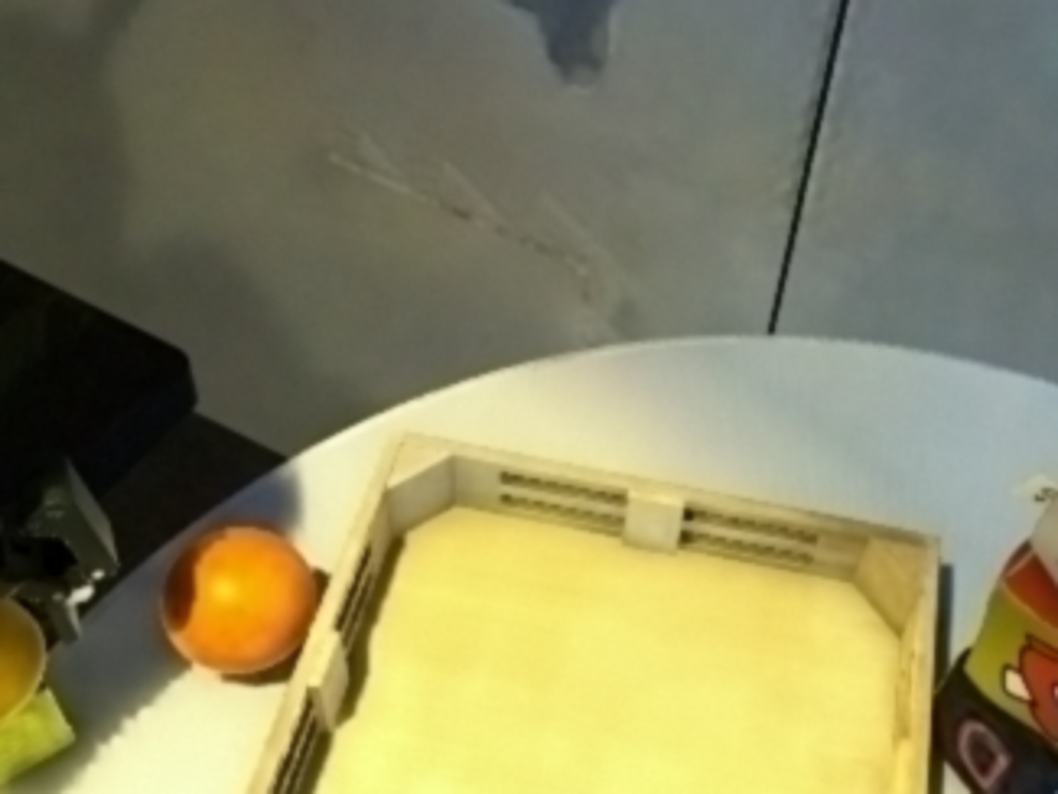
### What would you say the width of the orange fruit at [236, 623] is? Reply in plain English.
0.071 m, roughly.

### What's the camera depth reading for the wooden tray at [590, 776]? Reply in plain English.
Looks like 0.666 m.

